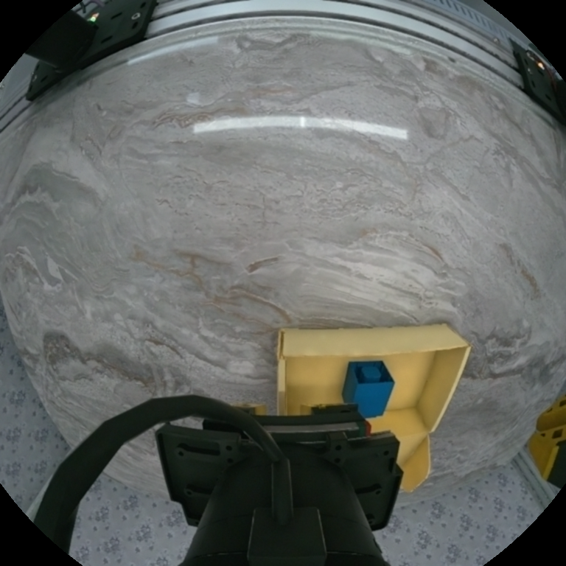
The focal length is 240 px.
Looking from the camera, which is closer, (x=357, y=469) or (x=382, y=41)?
(x=357, y=469)

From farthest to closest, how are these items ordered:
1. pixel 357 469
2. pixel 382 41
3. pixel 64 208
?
1. pixel 64 208
2. pixel 382 41
3. pixel 357 469

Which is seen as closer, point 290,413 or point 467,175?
point 467,175

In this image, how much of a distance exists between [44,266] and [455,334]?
421mm

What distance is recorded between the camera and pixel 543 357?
0.20 m

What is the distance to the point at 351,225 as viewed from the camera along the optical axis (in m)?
0.16

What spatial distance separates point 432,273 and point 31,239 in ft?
1.39

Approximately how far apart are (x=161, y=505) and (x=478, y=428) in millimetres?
640

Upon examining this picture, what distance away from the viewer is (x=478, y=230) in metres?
0.16

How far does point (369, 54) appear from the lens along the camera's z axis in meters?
0.12

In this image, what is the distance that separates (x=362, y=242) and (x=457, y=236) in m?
0.09

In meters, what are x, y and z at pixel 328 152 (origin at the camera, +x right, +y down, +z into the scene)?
(0.032, -0.091, 0.147)

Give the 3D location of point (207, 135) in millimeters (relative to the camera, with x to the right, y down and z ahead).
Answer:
(-55, -107, 145)

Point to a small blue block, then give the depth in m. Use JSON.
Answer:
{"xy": [374, 382], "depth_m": 0.167}

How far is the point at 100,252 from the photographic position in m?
0.17

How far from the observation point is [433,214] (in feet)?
0.51

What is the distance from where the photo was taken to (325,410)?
10.7 centimetres

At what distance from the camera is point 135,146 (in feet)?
0.48
